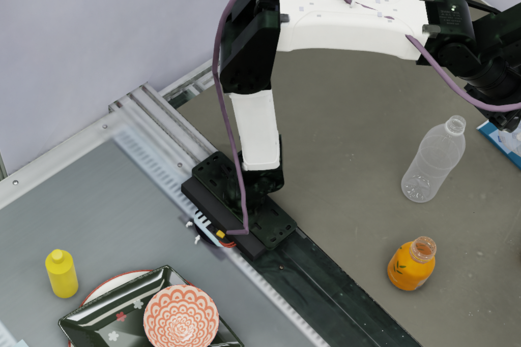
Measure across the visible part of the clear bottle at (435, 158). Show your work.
Physical span: about 6.5 cm
Edge pixels: (419, 147), (452, 169)
Span in the image = sqrt((452 - 419)^2 + (169 - 147)^2) = 40 px
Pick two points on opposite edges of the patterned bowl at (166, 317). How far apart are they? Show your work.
Physical span: about 11.1 cm
Edge pixels: (143, 320), (219, 320)
Span in the image = 219 - 143 = 76 px
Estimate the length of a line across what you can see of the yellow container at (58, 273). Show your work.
Physical span: about 3.9 cm
Edge pixels: (49, 277), (74, 269)
Span in the image = sqrt((74 - 49)^2 + (277 - 269)^2) = 26 px
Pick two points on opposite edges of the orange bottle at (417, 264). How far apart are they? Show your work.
Physical span: about 6.4 cm
Edge pixels: (397, 250), (430, 274)
Span in the image = sqrt((430 - 397)^2 + (274 - 250)^2) = 41 px
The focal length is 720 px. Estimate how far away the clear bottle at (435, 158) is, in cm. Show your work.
Depth = focal length * physical span / span in the image = 720 * 6.5 / 40 = 117.0 cm
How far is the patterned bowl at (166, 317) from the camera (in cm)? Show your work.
Depth = focal length * physical span / span in the image = 720 * 11.1 / 76 = 105.2 cm
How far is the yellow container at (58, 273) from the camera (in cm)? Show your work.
Depth = focal length * physical span / span in the image = 720 * 3.9 / 26 = 108.0 cm
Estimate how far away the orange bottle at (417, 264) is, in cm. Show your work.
Depth = focal length * physical span / span in the image = 720 * 6.4 / 41 = 112.4 cm
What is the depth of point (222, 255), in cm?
120.3
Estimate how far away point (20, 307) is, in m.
1.12
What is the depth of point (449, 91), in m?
1.44
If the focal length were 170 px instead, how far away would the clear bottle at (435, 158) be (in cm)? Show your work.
Depth = focal length * physical span / span in the image = 170 * 6.5 / 40 = 27.6 cm
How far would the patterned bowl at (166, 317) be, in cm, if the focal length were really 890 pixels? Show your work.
Depth = focal length * physical span / span in the image = 890 * 11.1 / 76 = 130.0 cm
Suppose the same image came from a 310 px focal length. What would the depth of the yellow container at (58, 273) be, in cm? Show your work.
Depth = focal length * physical span / span in the image = 310 * 3.9 / 26 = 46.5 cm
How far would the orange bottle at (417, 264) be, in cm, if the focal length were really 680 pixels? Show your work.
Depth = focal length * physical span / span in the image = 680 * 6.4 / 41 = 106.1 cm
